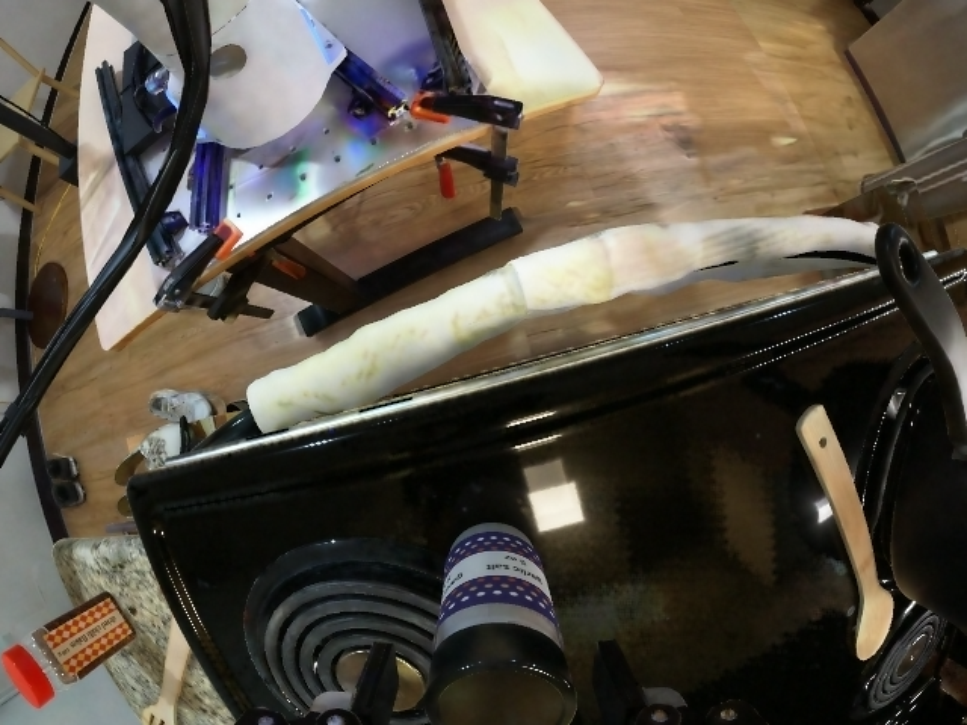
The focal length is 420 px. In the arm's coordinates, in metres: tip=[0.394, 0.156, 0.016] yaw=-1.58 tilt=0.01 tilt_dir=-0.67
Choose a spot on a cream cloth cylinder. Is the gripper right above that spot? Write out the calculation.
Cream cloth cylinder: pixel (333, 372)
Where the gripper would land: (490, 566)
Error right in the image ~ -0.101 m
Error up in the image ~ 0.102 m
Image right, in the arm's axes = (cos(yaw), sin(yaw)) = (cos(-1.58), sin(-1.58)) = (-0.009, -1.000)
Image up, in the arm's axes = (-sin(yaw), cos(yaw)) = (1.000, -0.009)
Move = error right * image right + error up * image up = -0.101 * (-0.009, -1.000) + 0.102 * (1.000, -0.009) = (0.103, 0.100) m
Target = tip + move = (0.394, 0.156) + (0.103, 0.100) = (0.497, 0.256) m
Length of the move = sqrt(0.103**2 + 0.100**2) = 0.144 m
Lined up (within 0.02 m)? 0.144 >= 0.02, so no
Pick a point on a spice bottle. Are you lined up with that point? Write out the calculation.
Spice bottle: pixel (488, 586)
Where the gripper would land: (490, 566)
Error right in the image ~ -0.002 m
Error up in the image ~ 0.026 m, ignoring height (the point only appears below the landing spot because of the viewpoint)
Image right, in the arm's axes = (cos(yaw), sin(yaw)) = (cos(-1.58), sin(-1.58)) = (-0.009, -1.000)
Image up, in the arm's axes = (-sin(yaw), cos(yaw)) = (1.000, -0.009)
Move = error right * image right + error up * image up = -0.002 * (-0.009, -1.000) + 0.026 * (1.000, -0.009) = (0.026, 0.002) m
Target = tip + move = (0.394, 0.156) + (0.026, 0.002) = (0.420, 0.158) m
Length of the move = sqrt(0.026**2 + 0.002**2) = 0.026 m
Lined up (within 0.02 m)? 0.026 >= 0.02, so no
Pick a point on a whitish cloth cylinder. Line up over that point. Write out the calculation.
Whitish cloth cylinder: pixel (585, 280)
Where the gripper would land: (490, 566)
Error right in the image ~ 0.062 m
Error up in the image ~ 0.160 m
Image right, in the arm's axes = (cos(yaw), sin(yaw)) = (cos(-1.58), sin(-1.58)) = (-0.009, -1.000)
Image up, in the arm's axes = (-sin(yaw), cos(yaw)) = (1.000, -0.009)
Move = error right * image right + error up * image up = 0.062 * (-0.009, -1.000) + 0.160 * (1.000, -0.009) = (0.159, -0.063) m
Target = tip + move = (0.394, 0.156) + (0.159, -0.063) = (0.553, 0.093) m
Length of the move = sqrt(0.159**2 + (-0.063)**2) = 0.171 m
Lined up before the move (within 0.02 m)? 0.171 >= 0.02, so no
